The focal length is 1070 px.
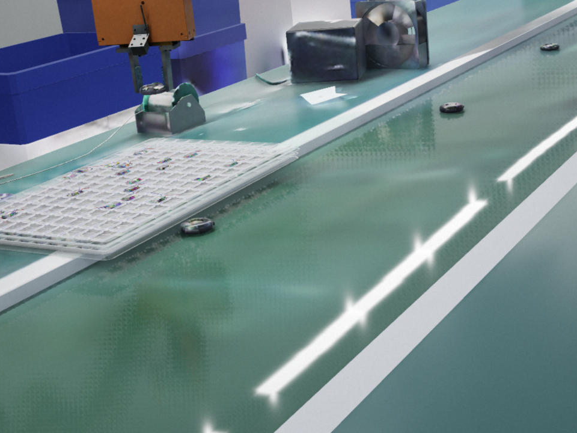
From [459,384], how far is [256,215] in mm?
630

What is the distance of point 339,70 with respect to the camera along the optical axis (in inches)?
89.80

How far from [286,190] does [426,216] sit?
10.47 inches

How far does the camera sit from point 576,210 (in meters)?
1.316

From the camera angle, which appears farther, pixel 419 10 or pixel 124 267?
pixel 419 10

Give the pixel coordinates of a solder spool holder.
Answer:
(170,113)

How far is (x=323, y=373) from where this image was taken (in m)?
0.997

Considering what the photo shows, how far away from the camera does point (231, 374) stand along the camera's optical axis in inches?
39.94

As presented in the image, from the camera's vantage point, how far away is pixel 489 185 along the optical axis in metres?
1.515

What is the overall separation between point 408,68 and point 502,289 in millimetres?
1314

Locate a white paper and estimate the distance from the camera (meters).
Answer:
(309, 97), 2.148 meters

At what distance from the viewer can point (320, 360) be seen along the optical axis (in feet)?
3.360

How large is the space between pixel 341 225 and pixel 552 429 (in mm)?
626

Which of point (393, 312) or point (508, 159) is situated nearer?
point (393, 312)

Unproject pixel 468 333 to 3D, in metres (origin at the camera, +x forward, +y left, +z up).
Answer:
(1.005, -0.170, -0.110)

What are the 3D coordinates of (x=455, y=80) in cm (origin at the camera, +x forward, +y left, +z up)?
(226.8, -35.6, 28.9)

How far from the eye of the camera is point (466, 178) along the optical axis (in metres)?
1.562

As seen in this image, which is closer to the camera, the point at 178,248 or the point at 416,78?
the point at 178,248

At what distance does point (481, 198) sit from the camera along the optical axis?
4.799 ft
